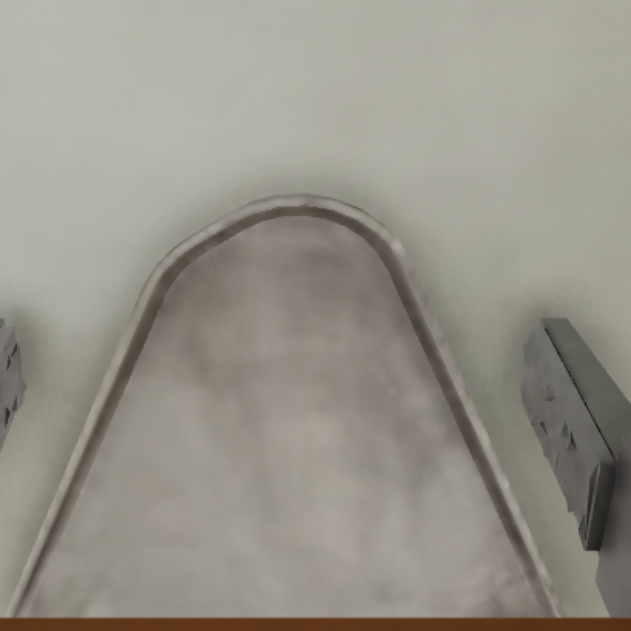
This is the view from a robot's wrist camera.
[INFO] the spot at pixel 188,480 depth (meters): 0.187
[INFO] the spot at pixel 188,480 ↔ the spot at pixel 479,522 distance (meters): 0.058
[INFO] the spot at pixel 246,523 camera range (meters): 0.190
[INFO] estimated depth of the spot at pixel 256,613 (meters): 0.198
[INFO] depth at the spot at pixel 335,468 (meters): 0.185
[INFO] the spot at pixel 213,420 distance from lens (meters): 0.181
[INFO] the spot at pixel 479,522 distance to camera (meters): 0.196
